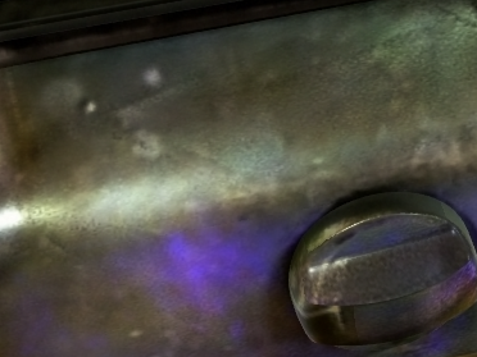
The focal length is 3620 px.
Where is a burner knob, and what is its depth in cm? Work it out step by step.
Location: (396, 274)
Edges: (292, 301), (471, 241)
Apparent size = √((471 - 292)² + (301 - 241)²) = 189 px
Physical size ≈ 5.0 cm
Depth = focal length × physical size / apparent size = 3620 × 5.0 / 189 = 95.8 cm
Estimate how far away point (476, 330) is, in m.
0.986
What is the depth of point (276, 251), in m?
0.955
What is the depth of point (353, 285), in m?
0.947
